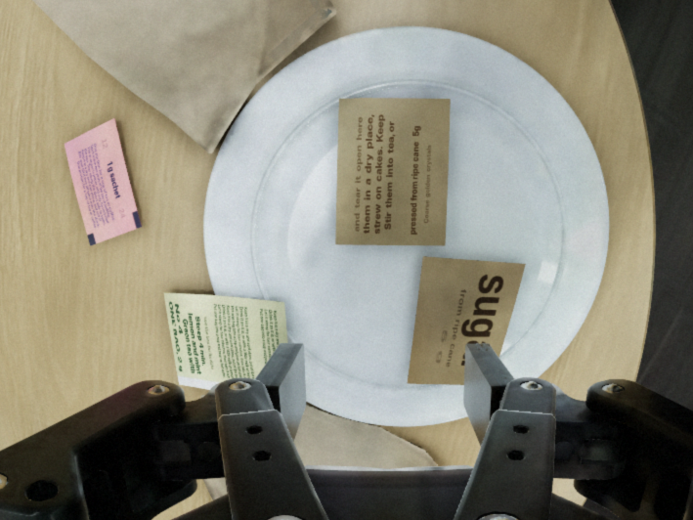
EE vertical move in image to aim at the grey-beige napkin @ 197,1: up
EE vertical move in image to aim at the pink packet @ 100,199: up
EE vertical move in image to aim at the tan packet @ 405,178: up
